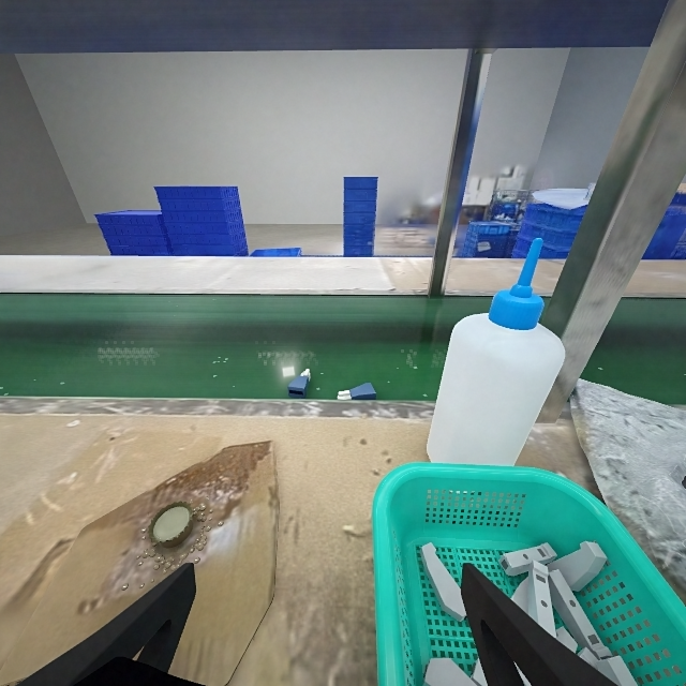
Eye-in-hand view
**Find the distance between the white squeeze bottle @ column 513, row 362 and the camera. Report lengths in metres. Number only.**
0.176

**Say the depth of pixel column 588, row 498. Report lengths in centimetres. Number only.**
18.9

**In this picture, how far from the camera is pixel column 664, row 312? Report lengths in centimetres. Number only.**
62.6

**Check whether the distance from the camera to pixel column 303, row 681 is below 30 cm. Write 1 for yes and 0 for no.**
1

